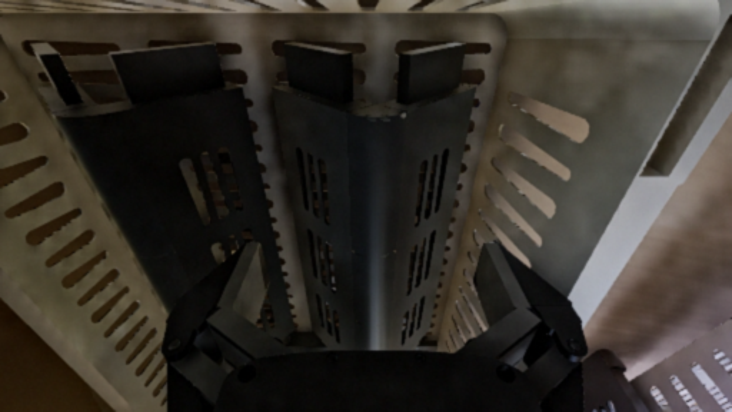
Guess how far pixel 137,39 is from the lens. [centimetres]

I'd estimate 14.1cm.

Determine the left-right offset of pixel 30,119 from the fingertips. [centimetres]

I'd say 16.8cm left.

left or right of the gripper, pixel 137,39?

For pixel 137,39, it's left.

Measure the sideways offset of pixel 203,87 from the jaws. [centimetres]

Around 7.3cm left.

